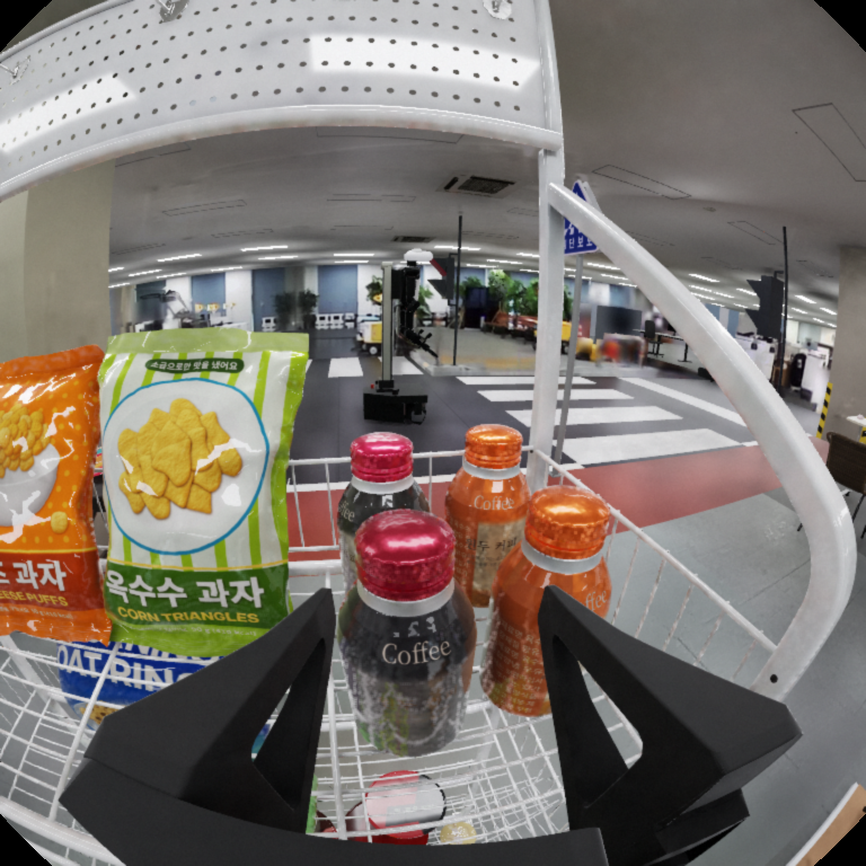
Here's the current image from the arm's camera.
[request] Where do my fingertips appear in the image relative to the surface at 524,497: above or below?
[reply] below
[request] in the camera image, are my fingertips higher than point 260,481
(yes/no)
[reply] no
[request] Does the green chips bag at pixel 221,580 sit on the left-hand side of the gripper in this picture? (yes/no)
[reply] yes
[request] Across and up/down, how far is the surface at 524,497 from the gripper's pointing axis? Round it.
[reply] 6 centimetres to the right, then 4 centimetres down
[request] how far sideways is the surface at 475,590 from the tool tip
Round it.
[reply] 3 centimetres to the right
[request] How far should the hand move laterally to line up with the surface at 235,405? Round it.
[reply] 12 centimetres to the left
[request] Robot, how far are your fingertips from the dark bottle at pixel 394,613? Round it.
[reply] 3 centimetres
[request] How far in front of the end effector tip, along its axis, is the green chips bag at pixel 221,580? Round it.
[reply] 8 centimetres
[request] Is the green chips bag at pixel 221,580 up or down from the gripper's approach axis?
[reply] down
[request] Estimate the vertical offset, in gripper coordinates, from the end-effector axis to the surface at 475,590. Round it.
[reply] 11 centimetres down
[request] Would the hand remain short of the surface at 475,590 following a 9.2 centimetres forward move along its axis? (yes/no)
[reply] yes
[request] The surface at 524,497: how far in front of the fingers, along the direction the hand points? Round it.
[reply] 14 centimetres
